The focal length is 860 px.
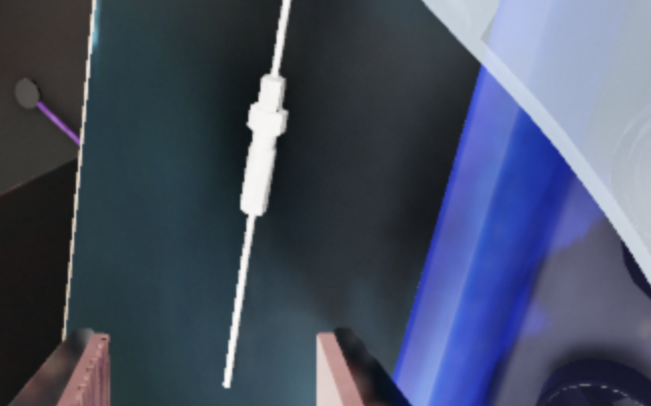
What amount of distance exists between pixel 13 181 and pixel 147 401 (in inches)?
24.41

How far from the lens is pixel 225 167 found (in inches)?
8.20

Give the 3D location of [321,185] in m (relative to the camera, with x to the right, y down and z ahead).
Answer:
(-0.001, -0.004, 0.200)

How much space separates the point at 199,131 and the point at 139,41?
0.027m

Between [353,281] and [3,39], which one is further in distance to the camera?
[3,39]

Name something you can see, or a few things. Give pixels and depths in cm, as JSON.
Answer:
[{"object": "black end cap", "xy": [581, 393], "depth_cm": 18.2}]

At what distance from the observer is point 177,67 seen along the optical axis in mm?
204

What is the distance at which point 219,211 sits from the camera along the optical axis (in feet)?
0.700

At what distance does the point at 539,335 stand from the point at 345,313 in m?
0.045

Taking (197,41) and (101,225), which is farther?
(101,225)

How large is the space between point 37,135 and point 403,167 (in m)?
0.652

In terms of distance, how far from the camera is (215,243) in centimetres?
21.7

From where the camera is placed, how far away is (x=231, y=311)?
8.76 inches

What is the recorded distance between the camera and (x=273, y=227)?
0.686 ft

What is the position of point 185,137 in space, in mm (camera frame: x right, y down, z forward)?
(-34, -16, 210)

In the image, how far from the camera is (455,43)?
7.01 inches

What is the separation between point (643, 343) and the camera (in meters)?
0.182

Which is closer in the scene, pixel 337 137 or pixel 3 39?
pixel 337 137
